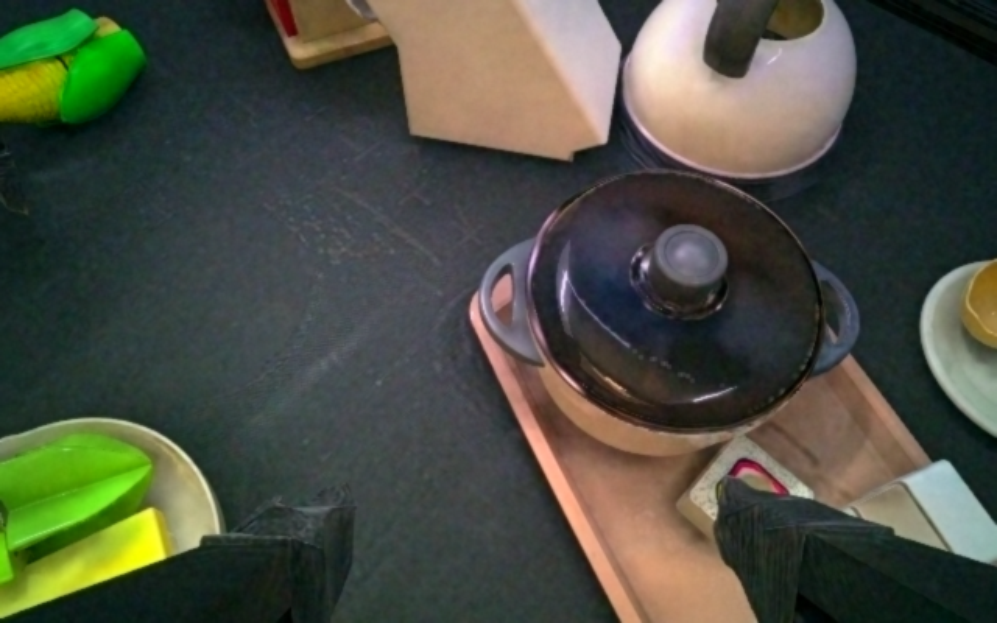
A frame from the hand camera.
I need to know whether the green toy husk near column 42, row 47 is less than 20 cm from the hand's fingertips. True or false? -> false
Test item: indicate whether the dark toy pot lid near column 662, row 335 is located left or right of the gripper. -> right
alignment move for pixel column 50, row 52? -> left 23.3 cm / up 8.0 cm
Quick one: gripper-relative move to pixel column 915, row 172, all three components? -> right 22.5 cm / up 1.8 cm / forward 27.4 cm
Relative to my fingertips, how far to the side is pixel column 734, row 452? -> right 8.9 cm
remaining end effector advance to the cream toy pot near column 516, row 267? -> roughly 16.4 cm
Estimate how far from the lens the dark toy pot lid near column 662, row 335 is. -> roughly 24.2 cm
